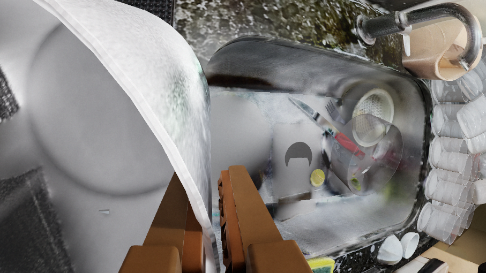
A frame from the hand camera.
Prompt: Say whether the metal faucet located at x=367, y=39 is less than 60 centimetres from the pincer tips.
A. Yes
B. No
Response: A.

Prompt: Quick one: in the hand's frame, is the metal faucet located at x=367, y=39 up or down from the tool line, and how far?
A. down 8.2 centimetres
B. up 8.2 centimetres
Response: B.

